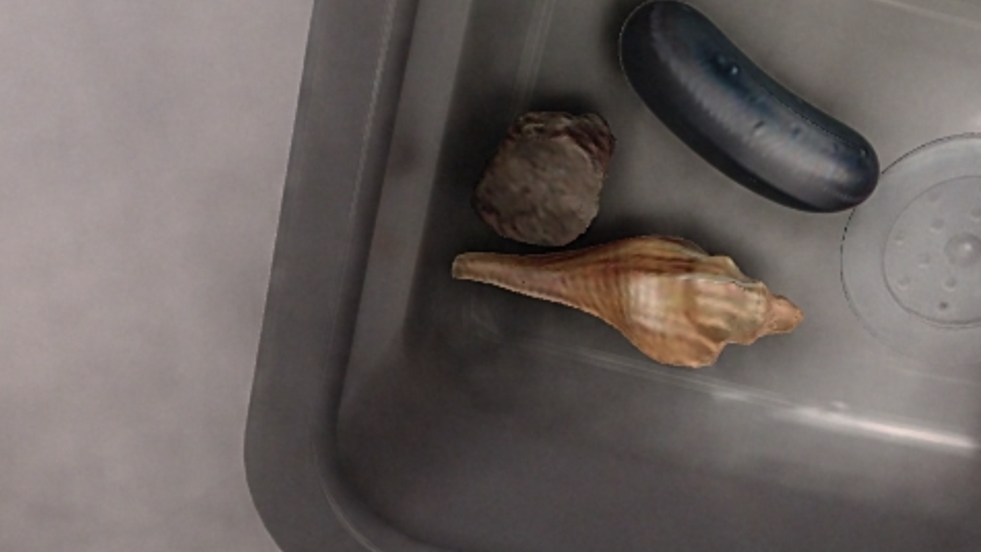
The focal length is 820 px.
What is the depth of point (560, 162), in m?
0.185
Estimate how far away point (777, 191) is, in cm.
18.6
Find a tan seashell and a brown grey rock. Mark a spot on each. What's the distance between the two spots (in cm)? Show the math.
Tan seashell: at (692, 294), depth: about 18.6 cm
Brown grey rock: at (540, 191), depth: about 18.5 cm
Offset across the image: about 4.2 cm
Depth offset = 18.6 - 18.5 = 0.1 cm
Straight-line distance = sqrt(offset across the image^2 + depth offset^2) = sqrt(4.2^2 + 0.1^2) = 4.2 cm
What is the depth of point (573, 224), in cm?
18.8
